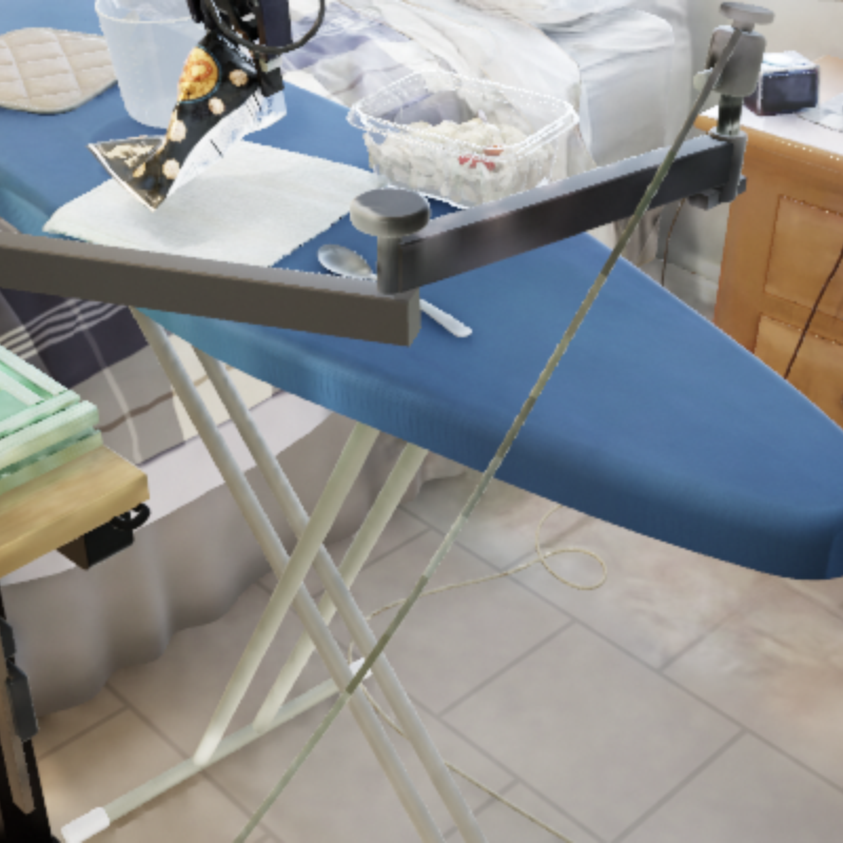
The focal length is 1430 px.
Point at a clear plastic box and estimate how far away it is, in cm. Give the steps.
Pixel: (430, 102)
Endpoints: (347, 112), (554, 164)
Apparent size = sqrt((554 - 347)^2 + (164 - 112)^2) = 213 px
Actual size ≈ 19.3 cm
Depth = focal length * actual size / apparent size = 1430 * 19.3 / 213 = 129.6 cm
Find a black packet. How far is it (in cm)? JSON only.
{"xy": [194, 146], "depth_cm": 123.9}
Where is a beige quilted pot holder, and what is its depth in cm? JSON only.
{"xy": [57, 60], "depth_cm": 158.6}
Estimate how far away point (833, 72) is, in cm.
233.0
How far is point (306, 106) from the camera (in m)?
1.491
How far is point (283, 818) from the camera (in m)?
1.858
